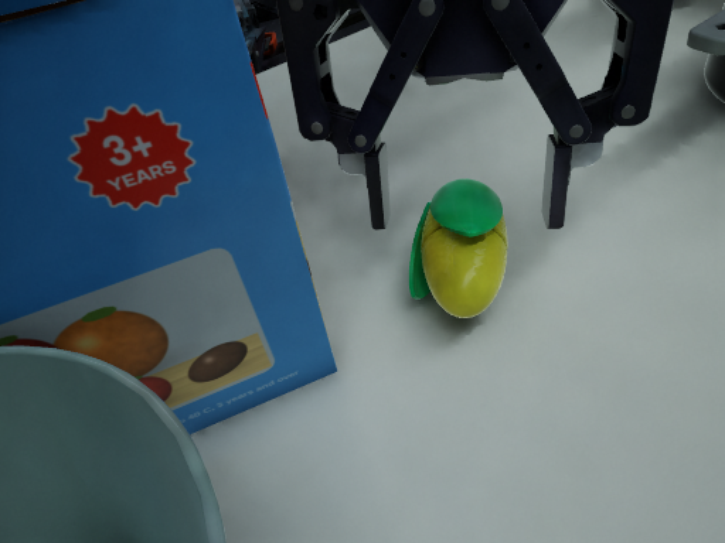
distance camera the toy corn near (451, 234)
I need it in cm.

22.5

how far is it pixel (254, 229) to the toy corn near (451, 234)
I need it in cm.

9.5

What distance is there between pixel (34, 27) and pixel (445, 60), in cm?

13.9

